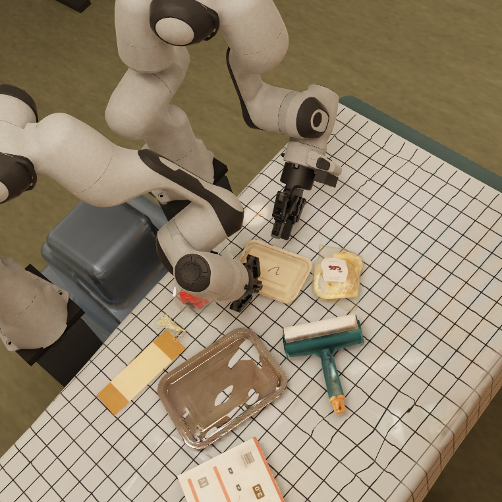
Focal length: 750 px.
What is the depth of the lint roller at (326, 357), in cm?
154.6
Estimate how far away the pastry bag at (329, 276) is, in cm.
163.8
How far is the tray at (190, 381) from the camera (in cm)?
157.6
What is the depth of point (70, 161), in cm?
120.7
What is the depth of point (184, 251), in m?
1.37
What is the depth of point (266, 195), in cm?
184.0
